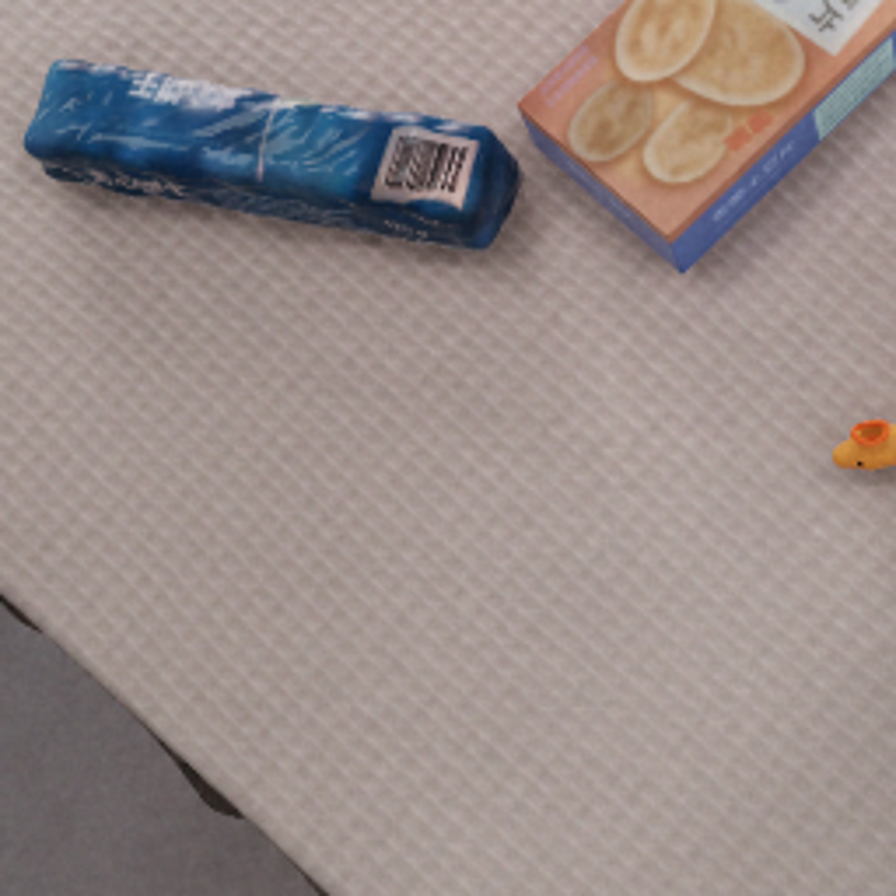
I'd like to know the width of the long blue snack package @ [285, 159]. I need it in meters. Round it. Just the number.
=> 0.05
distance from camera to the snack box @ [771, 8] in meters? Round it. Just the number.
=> 0.97
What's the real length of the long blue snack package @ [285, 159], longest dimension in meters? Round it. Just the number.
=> 0.22
